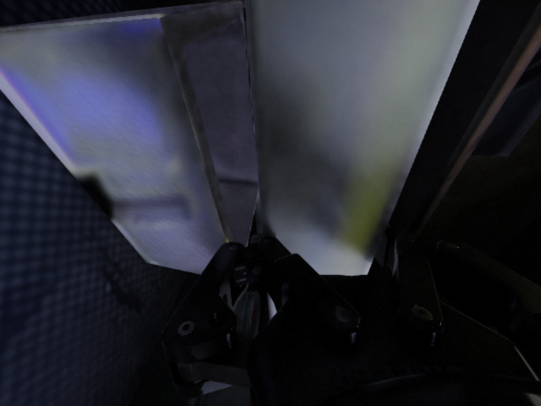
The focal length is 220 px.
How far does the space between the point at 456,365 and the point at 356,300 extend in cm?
3.0

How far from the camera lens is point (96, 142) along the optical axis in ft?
0.802

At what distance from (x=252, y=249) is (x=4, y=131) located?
30.8 centimetres

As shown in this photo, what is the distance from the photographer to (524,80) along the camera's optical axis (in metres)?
0.537

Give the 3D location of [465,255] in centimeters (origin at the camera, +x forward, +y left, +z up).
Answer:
(10.1, -9.1, -2.5)

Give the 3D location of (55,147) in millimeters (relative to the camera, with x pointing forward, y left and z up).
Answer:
(265, 264, 68)

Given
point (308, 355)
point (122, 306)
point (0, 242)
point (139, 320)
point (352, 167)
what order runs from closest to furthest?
1. point (308, 355)
2. point (352, 167)
3. point (0, 242)
4. point (122, 306)
5. point (139, 320)

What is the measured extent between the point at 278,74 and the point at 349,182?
5.2cm

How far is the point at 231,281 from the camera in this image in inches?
4.50

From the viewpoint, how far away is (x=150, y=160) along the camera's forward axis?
24.5 centimetres

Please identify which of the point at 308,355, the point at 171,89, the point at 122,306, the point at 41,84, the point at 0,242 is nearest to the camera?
the point at 308,355

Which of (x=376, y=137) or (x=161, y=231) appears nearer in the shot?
(x=376, y=137)

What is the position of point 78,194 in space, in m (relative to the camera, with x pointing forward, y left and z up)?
(0.309, 0.275, 0.011)

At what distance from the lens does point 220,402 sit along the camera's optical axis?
0.703m

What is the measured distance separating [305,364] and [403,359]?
28mm

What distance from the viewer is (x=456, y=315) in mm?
74

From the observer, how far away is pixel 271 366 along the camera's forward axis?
0.060 metres

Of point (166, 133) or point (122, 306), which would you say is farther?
point (122, 306)

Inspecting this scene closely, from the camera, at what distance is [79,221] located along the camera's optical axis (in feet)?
1.020

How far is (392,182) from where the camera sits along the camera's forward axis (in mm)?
92

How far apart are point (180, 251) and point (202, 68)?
349mm

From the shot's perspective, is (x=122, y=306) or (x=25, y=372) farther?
(x=122, y=306)

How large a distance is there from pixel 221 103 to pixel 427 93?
1.497 feet
